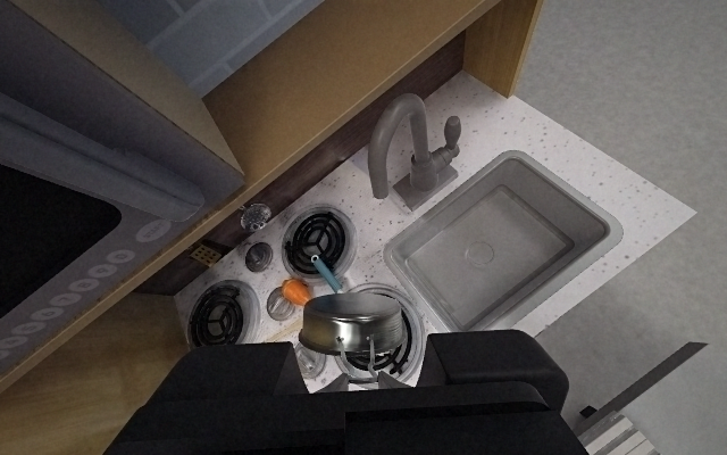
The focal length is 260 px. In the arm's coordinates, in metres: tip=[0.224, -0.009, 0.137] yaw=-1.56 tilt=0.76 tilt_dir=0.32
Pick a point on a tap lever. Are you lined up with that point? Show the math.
Tap lever: pixel (452, 124)
Spot straight below the gripper: (406, 344)
Gap right in the picture ~ 0.097 m
Gap up in the picture ~ 0.256 m
Picture right, in the arm's axes = (cos(yaw), sin(yaw)) = (cos(-1.56), sin(-1.56)) = (0.011, -1.000)
Picture up, in the arm's axes = (-sin(yaw), cos(yaw)) = (1.000, 0.011)
Move = gap right * picture right + gap up * picture up = 0.097 * (0.011, -1.000) + 0.256 * (1.000, 0.011) = (0.257, -0.094) m
Target = tip + move = (0.224, -0.009) + (0.257, -0.094) = (0.481, -0.103) m
Distance to move = sqrt(0.257**2 + (-0.094)**2) = 0.274 m
Lined up (within 0.02 m)? 0.274 >= 0.02, so no
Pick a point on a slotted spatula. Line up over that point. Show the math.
Slotted spatula: pixel (206, 249)
Spot straight below the gripper: (406, 344)
Gap right in the picture ~ -0.298 m
Gap up in the picture ~ 0.153 m
Picture right, in the arm's axes = (cos(yaw), sin(yaw)) = (cos(-1.56), sin(-1.56)) = (0.011, -1.000)
Picture up, in the arm's axes = (-sin(yaw), cos(yaw)) = (1.000, 0.011)
Move = gap right * picture right + gap up * picture up = -0.298 * (0.011, -1.000) + 0.153 * (1.000, 0.011) = (0.150, 0.300) m
Target = tip + move = (0.224, -0.009) + (0.150, 0.300) = (0.374, 0.291) m
Distance to move = sqrt(0.150**2 + 0.300**2) = 0.335 m
Already lined up (within 0.02 m)? 0.335 >= 0.02, so no
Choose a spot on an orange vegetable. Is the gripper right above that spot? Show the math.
Orange vegetable: pixel (301, 297)
Spot straight below the gripper: (406, 344)
Gap right in the picture ~ -0.145 m
Gap up in the picture ~ 0.070 m
Picture right, in the arm's axes = (cos(yaw), sin(yaw)) = (cos(-1.56), sin(-1.56)) = (0.011, -1.000)
Picture up, in the arm's axes = (-sin(yaw), cos(yaw)) = (1.000, 0.011)
Move = gap right * picture right + gap up * picture up = -0.145 * (0.011, -1.000) + 0.070 * (1.000, 0.011) = (0.068, 0.146) m
Target = tip + move = (0.224, -0.009) + (0.068, 0.146) = (0.292, 0.137) m
Distance to move = sqrt(0.068**2 + 0.146**2) = 0.161 m
Lined up (within 0.02 m)? 0.161 >= 0.02, so no
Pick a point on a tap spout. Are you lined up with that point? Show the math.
Tap spout: pixel (414, 104)
Spot straight below the gripper: (406, 344)
Gap right in the picture ~ 0.052 m
Gap up in the picture ~ 0.217 m
Picture right, in the arm's axes = (cos(yaw), sin(yaw)) = (cos(-1.56), sin(-1.56)) = (0.011, -1.000)
Picture up, in the arm's axes = (-sin(yaw), cos(yaw)) = (1.000, 0.011)
Move = gap right * picture right + gap up * picture up = 0.052 * (0.011, -1.000) + 0.217 * (1.000, 0.011) = (0.218, -0.050) m
Target = tip + move = (0.224, -0.009) + (0.218, -0.050) = (0.442, -0.059) m
Distance to move = sqrt(0.218**2 + (-0.050)**2) = 0.224 m
Lined up (within 0.02 m)? 0.224 >= 0.02, so no
